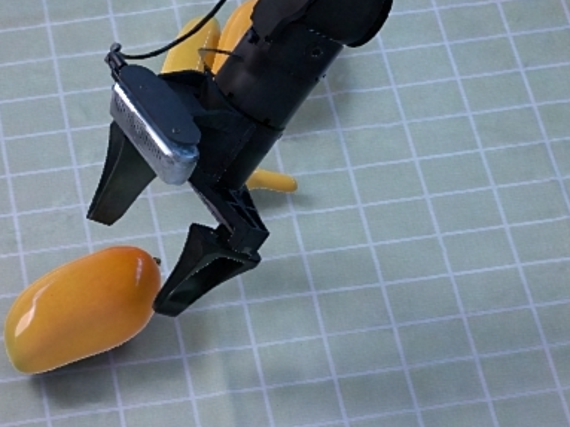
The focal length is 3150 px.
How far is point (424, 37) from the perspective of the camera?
2.322 meters

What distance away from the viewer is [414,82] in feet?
7.506

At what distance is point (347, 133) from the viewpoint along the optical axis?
224.9cm

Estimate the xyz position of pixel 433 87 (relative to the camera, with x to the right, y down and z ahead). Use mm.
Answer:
(108, -92, 2283)

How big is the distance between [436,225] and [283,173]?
0.120 metres

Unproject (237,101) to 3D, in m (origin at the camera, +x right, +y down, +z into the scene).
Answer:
(-0.030, -0.071, 2.010)

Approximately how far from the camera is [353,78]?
229.2cm

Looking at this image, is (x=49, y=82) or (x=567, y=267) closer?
(x=567, y=267)

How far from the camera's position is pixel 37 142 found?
225.0cm

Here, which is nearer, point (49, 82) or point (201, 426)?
point (201, 426)

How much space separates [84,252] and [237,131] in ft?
0.680

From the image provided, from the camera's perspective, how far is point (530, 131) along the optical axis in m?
2.247

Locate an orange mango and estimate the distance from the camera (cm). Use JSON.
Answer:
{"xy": [36, 328], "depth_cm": 205.5}

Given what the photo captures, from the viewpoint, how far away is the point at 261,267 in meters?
2.154

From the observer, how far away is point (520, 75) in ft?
7.517

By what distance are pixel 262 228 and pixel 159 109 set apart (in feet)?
0.354

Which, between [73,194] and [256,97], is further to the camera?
[73,194]

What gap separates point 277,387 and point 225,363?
0.041 metres
